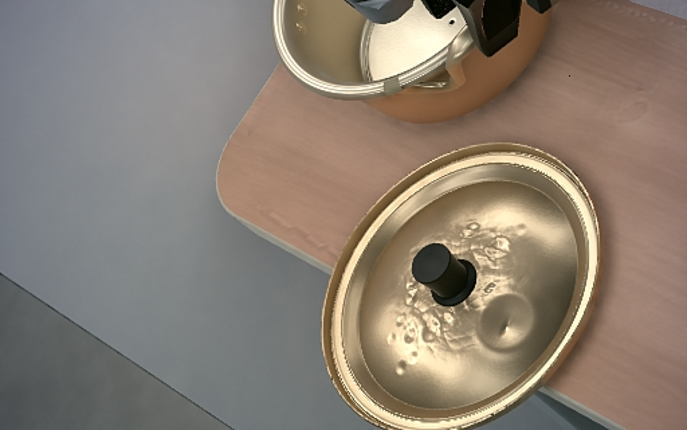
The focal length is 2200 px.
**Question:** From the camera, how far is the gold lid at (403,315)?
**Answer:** about 1.16 meters

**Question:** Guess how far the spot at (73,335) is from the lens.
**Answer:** about 2.42 meters

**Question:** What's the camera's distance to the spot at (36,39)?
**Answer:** about 1.20 meters

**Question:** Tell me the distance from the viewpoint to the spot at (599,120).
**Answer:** about 1.16 meters

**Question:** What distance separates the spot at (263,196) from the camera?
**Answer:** about 1.27 meters

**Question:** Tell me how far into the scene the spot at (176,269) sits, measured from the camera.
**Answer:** about 1.32 meters

